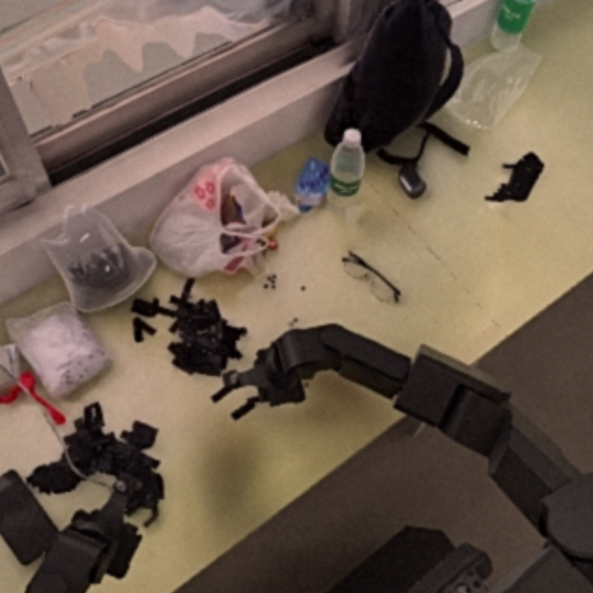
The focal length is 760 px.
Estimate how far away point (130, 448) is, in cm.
132.3
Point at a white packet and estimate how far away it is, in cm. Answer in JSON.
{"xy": [70, 345], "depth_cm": 135.9}
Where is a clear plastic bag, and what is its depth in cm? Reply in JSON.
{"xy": [487, 105], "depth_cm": 175.6}
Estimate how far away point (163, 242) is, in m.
1.46
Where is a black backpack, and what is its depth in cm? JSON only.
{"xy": [416, 51], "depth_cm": 149.3}
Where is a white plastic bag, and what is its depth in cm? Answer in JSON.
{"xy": [225, 219], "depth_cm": 149.9}
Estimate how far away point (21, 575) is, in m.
1.22
